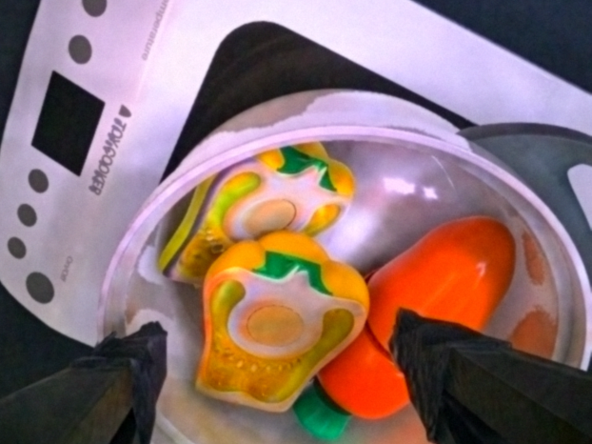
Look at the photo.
| sensor-to-toy food near column 299, row 324 distance | 7 inches |
